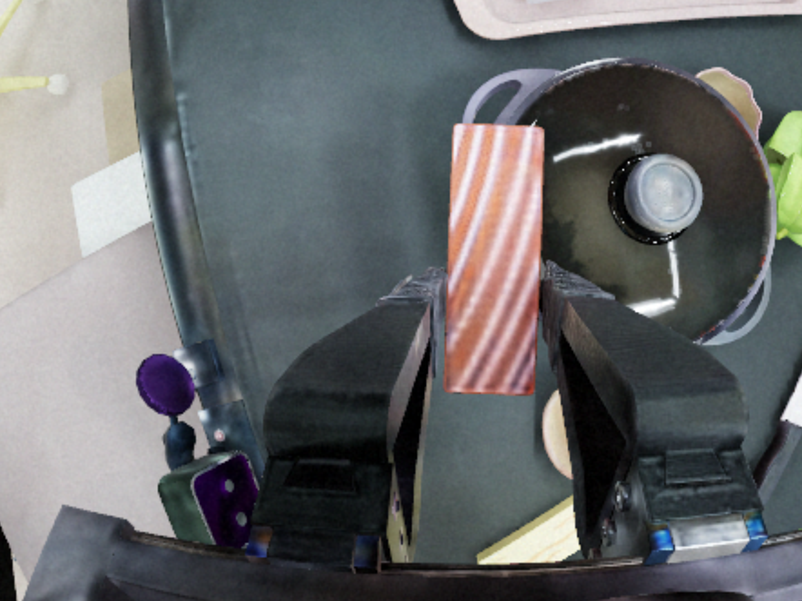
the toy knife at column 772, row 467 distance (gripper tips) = 21 centimeters
